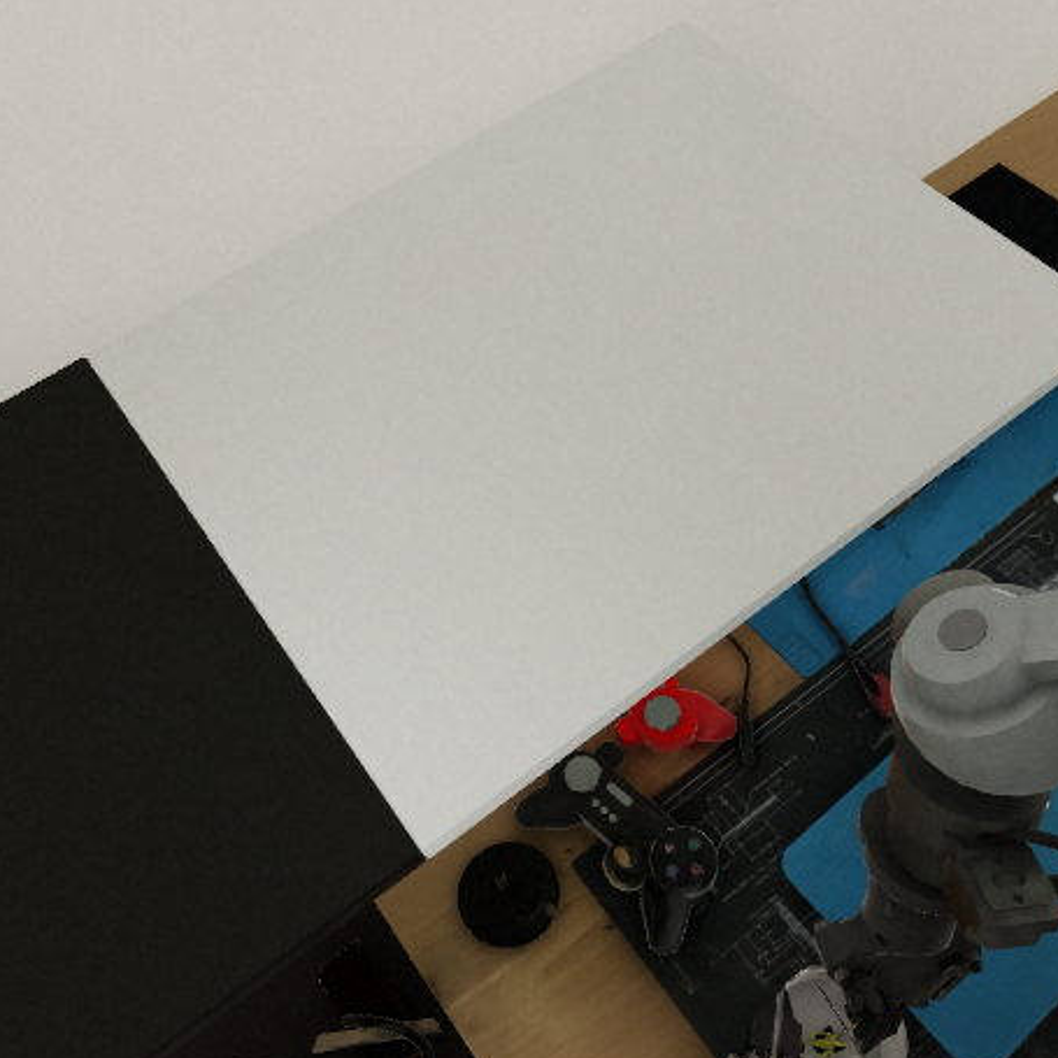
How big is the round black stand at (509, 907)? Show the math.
Actual span ~ 8.0 cm
Endpoints: (509, 842), (509, 948)
Span in pixels = 948 - 842 = 106 px
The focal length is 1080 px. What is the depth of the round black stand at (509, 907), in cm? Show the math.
Depth = focal length * actual span / span in pixels = 1080 * 8.0 / 106 = 81.5 cm
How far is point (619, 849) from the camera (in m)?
0.803
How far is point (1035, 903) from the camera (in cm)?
49.0
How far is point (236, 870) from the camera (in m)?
0.532
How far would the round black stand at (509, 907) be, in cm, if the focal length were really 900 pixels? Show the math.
Depth = focal length * actual span / span in pixels = 900 * 8.0 / 106 = 67.9 cm
